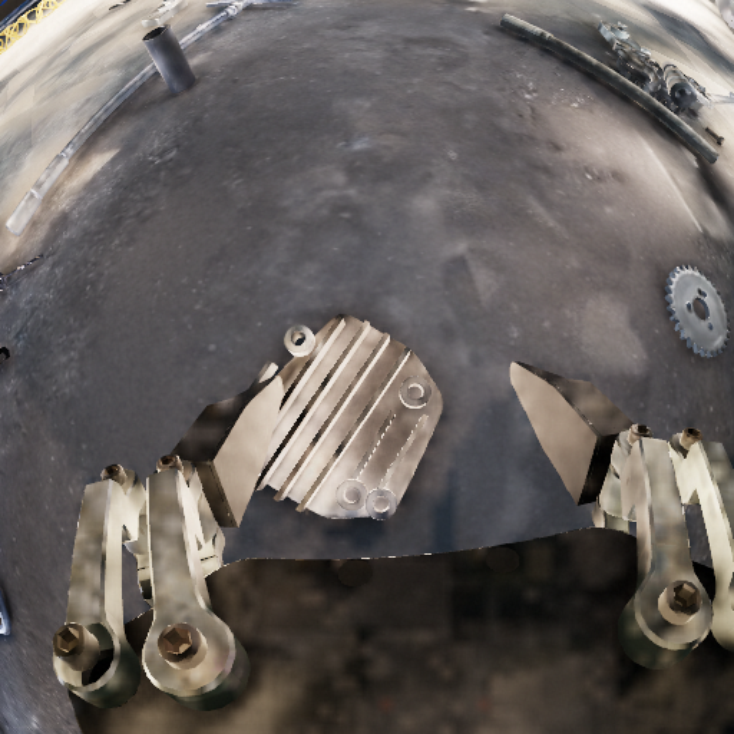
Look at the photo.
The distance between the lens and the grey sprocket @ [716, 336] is 0.165 meters.
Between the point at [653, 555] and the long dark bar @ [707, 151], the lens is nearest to the point at [653, 555].
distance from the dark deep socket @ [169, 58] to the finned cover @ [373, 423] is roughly 0.336 meters
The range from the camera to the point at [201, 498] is 0.069 meters.
